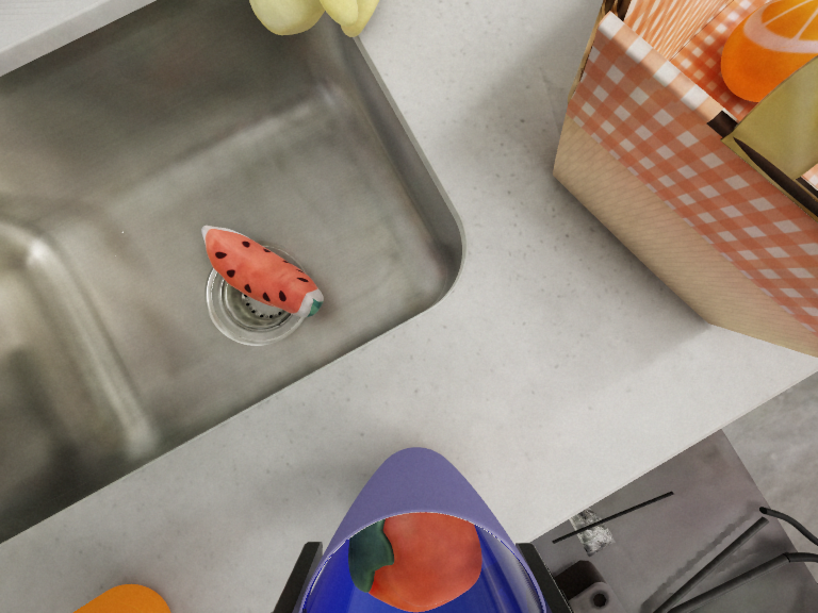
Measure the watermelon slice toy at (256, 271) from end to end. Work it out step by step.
True size: about 12.9 cm
Edges: (204, 240), (319, 309)
Apparent size = sqrt((319 - 204)^2 + (309 - 240)^2) = 134 px
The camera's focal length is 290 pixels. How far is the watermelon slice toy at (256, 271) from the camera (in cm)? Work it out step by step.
Depth = focal length * true size / apparent size = 290 * 12.9 / 134 = 27.9 cm
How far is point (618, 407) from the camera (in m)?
0.17
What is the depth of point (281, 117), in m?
0.32
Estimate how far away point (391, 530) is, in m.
0.11
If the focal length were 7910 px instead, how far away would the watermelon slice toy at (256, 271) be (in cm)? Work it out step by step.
Depth = focal length * true size / apparent size = 7910 * 12.9 / 134 = 761.5 cm
